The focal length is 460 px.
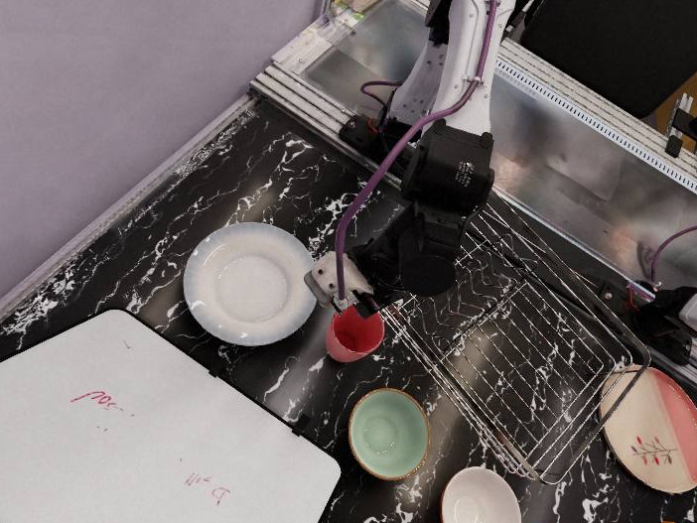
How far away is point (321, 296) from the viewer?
507 millimetres

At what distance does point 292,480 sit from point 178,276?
0.362 meters

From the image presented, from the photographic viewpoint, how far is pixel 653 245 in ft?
3.334

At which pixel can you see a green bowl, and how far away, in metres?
[395, 436], 0.706 metres

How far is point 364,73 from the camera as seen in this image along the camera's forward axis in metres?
1.036

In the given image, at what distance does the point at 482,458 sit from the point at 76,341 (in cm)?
61.8

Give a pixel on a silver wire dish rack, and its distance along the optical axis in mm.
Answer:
(443, 367), 664 mm

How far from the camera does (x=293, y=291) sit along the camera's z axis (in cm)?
75.7

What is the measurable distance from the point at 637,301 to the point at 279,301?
0.715 meters

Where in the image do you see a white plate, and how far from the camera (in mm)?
(252, 290), 757 mm

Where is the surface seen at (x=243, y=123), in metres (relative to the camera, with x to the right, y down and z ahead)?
(-0.208, -0.273, 0.903)

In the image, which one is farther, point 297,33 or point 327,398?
point 297,33

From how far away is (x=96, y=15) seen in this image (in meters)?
0.560

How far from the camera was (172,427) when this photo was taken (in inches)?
22.33

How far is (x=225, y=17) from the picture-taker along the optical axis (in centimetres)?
79.2

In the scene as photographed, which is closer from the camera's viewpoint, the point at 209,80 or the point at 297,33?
the point at 209,80

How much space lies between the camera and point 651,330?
0.875 metres

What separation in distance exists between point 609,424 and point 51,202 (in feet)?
3.214

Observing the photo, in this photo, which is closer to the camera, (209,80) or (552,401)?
(552,401)

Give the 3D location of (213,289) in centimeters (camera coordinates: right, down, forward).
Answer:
(-21.6, 4.5, 73.7)
